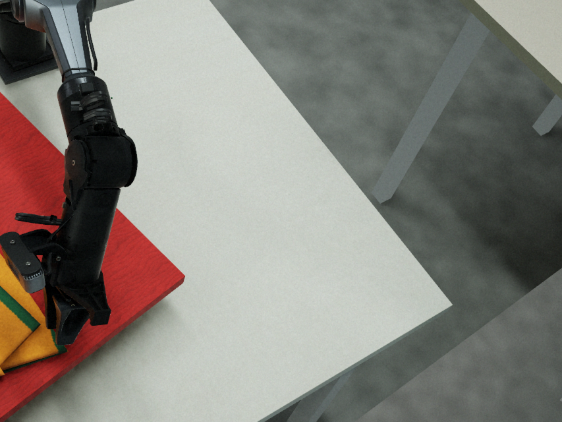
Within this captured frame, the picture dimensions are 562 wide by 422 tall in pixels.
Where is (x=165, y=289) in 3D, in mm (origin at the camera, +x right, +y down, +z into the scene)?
(-154, 105, 1154)

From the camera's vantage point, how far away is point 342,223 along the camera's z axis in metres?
1.383

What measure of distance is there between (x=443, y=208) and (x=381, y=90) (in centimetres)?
43.5

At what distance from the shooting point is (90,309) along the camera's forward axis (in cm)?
95.2

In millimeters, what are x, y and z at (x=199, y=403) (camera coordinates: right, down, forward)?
(-109, 258, 1161)

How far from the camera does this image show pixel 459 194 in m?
2.463

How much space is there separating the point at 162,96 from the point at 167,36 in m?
0.140

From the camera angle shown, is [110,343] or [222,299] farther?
[222,299]

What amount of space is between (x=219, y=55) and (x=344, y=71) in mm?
1156

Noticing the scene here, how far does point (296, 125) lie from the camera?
1475 millimetres

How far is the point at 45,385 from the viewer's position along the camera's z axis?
105.1 centimetres

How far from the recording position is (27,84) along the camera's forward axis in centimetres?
139.1

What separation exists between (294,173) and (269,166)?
44 millimetres

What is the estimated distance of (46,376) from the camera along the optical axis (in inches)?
41.38

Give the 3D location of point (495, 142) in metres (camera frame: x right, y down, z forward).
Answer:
(0.645, -0.207, 2.612)

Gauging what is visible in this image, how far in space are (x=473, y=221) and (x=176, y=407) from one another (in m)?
1.455

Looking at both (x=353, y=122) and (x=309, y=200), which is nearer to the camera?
(x=309, y=200)

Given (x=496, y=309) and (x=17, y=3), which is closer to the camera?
(x=17, y=3)

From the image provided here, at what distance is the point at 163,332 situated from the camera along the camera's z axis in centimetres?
120.6

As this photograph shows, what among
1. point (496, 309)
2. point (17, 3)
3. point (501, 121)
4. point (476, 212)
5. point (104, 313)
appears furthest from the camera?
point (501, 121)

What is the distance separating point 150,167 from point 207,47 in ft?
0.948

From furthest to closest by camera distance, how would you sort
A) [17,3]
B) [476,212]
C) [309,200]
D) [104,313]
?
1. [476,212]
2. [309,200]
3. [17,3]
4. [104,313]

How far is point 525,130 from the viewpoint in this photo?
2.669m
